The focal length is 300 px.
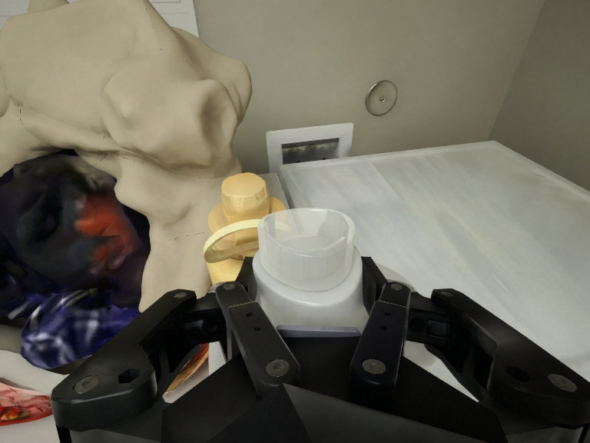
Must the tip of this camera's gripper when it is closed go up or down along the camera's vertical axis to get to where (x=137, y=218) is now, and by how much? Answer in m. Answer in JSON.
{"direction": "up", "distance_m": 0.031}

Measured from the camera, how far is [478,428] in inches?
2.77

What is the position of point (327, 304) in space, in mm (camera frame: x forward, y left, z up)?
(134, -15, -37)

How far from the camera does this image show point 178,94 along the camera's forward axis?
0.830ft

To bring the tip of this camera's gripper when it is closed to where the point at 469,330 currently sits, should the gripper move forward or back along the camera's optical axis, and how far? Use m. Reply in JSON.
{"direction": "back", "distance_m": 0.073}

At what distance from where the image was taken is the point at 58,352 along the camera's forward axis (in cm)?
29.4

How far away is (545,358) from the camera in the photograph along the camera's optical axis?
0.087m

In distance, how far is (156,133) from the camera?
243 millimetres

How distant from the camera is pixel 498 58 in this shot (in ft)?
3.088

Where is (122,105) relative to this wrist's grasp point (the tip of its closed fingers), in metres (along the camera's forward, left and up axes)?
(0.050, 0.141, 0.117)

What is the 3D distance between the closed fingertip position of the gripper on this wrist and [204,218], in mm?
180

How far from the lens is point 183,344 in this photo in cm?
12.2

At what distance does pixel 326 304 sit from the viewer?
134 millimetres

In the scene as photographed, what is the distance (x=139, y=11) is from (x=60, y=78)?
9.6 cm

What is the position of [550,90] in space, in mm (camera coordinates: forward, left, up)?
(888, -760, 390)

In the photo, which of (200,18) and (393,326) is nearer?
(393,326)

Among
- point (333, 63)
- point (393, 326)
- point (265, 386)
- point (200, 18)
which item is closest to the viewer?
point (265, 386)

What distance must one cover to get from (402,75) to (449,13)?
0.187 m

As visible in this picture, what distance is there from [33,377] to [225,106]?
0.328 metres

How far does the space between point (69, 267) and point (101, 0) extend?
256 millimetres

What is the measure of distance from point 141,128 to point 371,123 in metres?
0.851

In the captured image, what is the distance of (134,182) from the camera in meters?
0.296

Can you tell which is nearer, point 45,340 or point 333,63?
point 45,340

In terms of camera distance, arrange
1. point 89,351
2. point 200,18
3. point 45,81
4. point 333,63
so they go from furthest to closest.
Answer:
point 333,63 > point 200,18 > point 89,351 > point 45,81

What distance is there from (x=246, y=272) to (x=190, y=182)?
0.636ft

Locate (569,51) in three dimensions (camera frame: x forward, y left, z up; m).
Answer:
(0.825, -0.759, 0.470)

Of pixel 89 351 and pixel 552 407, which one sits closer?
pixel 552 407
